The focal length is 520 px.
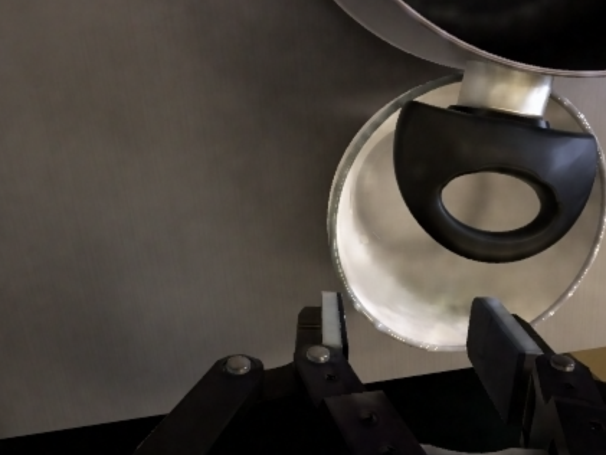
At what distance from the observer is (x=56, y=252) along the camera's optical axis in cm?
29.1

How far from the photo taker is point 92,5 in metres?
0.258

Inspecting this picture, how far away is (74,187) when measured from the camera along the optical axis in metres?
0.282

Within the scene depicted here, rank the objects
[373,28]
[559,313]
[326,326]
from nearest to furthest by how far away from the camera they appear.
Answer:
1. [326,326]
2. [373,28]
3. [559,313]

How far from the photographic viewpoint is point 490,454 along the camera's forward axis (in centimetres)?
9.5

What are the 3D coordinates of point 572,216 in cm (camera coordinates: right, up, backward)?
(10.4, 0.4, -20.1)

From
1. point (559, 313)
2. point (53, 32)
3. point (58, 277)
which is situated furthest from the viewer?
point (559, 313)

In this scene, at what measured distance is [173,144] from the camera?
0.282 m

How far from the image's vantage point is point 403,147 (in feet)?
0.629

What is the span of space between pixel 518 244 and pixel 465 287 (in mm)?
92

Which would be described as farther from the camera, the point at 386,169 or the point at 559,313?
the point at 559,313

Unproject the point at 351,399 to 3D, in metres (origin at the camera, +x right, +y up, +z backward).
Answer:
(0.009, -0.033, -0.099)

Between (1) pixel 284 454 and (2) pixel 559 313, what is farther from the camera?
(1) pixel 284 454

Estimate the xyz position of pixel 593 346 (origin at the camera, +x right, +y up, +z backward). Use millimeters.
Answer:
(197, -80, -351)

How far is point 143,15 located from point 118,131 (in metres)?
0.061

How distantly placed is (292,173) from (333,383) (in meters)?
0.194

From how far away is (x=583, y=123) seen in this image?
22.5 cm

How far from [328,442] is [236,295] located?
0.717 ft

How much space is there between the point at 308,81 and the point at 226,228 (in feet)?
0.308

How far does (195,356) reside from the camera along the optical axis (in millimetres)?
318

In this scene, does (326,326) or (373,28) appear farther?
(373,28)

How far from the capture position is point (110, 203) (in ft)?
0.940

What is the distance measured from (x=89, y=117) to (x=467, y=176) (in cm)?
21.1
